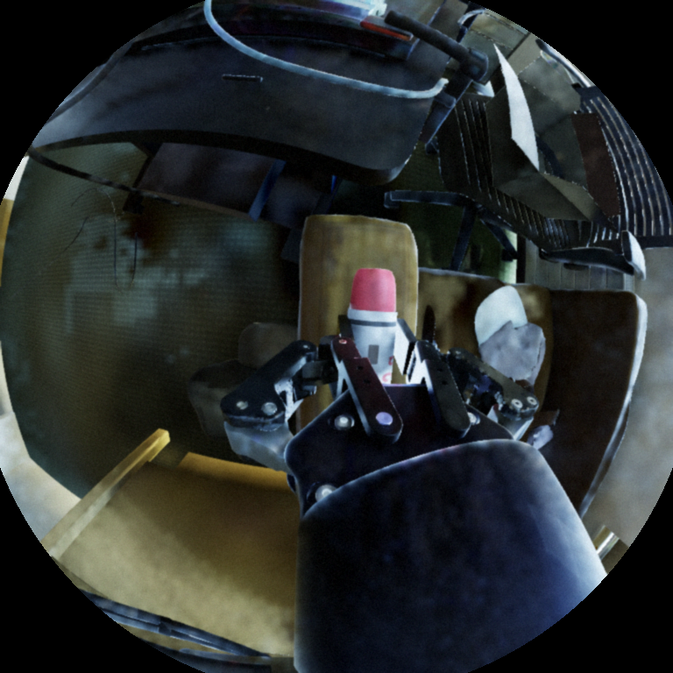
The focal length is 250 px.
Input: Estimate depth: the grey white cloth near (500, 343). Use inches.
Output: 16.4 inches
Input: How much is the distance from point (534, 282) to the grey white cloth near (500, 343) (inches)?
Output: 20.4 inches
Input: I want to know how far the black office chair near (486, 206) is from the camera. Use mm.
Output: 415 millimetres
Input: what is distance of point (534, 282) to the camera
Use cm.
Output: 68.6 centimetres
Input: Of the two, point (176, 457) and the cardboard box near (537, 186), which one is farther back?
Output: point (176, 457)
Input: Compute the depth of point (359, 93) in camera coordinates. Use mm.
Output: 122 millimetres
